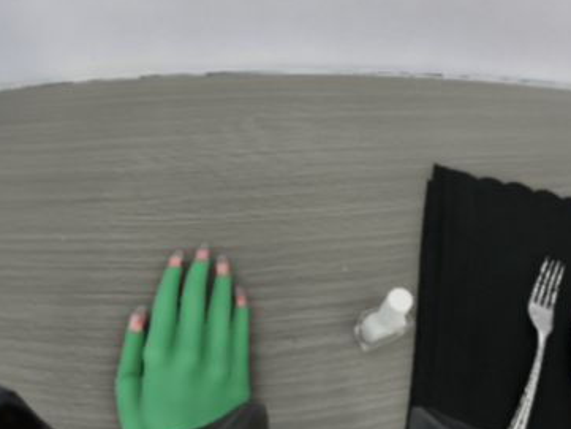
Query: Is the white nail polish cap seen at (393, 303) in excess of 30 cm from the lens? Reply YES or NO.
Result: NO.
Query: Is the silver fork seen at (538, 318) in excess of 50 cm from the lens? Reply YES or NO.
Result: NO.
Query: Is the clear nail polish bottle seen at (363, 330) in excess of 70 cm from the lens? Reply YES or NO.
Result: NO.
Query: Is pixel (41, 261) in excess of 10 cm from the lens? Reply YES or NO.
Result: YES.
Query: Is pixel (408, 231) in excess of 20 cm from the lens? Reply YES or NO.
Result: YES.
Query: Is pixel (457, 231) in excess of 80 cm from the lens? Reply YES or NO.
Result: NO.
